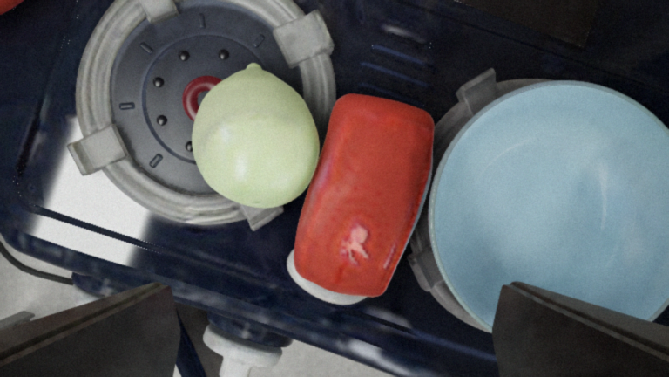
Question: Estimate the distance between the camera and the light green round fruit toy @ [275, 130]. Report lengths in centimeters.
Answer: around 18.7cm

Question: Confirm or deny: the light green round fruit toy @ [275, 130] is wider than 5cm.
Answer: no

